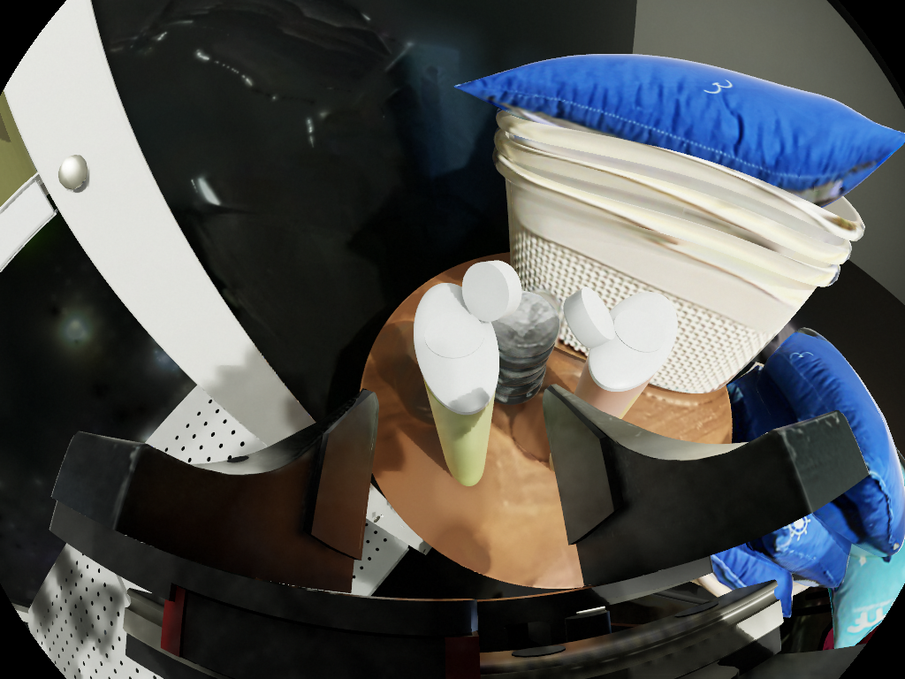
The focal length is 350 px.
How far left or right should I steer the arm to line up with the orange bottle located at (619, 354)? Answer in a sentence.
The left/right gap between the gripper fingers and the orange bottle located at (619, 354) measures 10.4 centimeters right.

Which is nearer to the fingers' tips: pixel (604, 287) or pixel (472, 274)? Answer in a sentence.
The hand is nearer to either pixel (604, 287) or pixel (472, 274), and that one is pixel (472, 274).

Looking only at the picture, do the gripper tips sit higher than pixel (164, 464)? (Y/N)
Y.

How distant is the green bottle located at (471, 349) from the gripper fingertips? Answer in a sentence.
The green bottle located at (471, 349) sits 7.6 centimeters from the gripper's fingertips.

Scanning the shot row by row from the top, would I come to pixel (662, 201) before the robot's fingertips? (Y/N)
Y.

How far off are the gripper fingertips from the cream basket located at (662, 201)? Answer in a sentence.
The straight-line distance between the gripper tips and the cream basket located at (662, 201) is 22.5 centimeters.

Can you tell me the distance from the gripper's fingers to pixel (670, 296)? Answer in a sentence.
Measured from the fingertips, pixel (670, 296) is 25.6 centimeters away.

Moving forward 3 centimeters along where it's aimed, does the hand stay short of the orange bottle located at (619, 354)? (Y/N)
Y.

